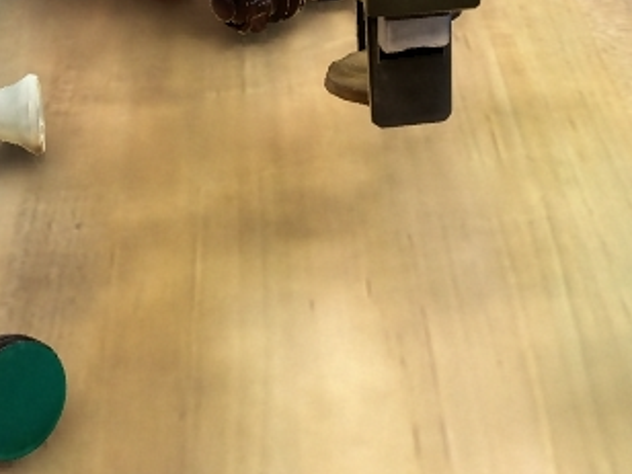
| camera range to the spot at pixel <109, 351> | 365 mm. |
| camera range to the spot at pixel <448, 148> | 435 mm. |
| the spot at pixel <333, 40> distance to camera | 501 mm. |
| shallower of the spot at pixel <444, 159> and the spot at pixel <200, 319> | The spot at pixel <200, 319>. |
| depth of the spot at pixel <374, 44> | 367 mm. |
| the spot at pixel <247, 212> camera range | 414 mm. |
